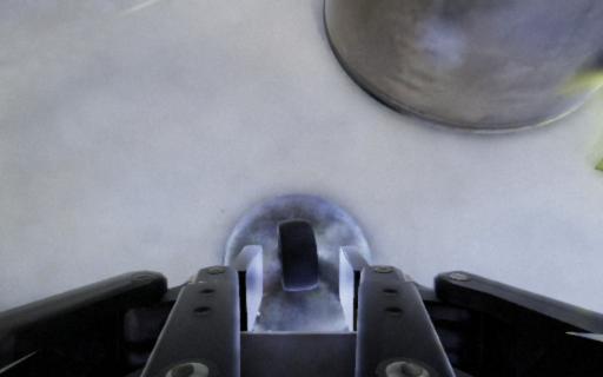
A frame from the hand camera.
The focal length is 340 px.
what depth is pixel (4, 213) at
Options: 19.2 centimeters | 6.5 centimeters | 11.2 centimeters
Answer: 19.2 centimeters
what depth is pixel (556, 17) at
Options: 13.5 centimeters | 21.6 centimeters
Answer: 13.5 centimeters
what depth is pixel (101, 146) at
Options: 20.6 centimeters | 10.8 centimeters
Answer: 20.6 centimeters
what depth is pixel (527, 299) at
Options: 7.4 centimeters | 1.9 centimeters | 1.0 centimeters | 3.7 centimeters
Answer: 7.4 centimeters
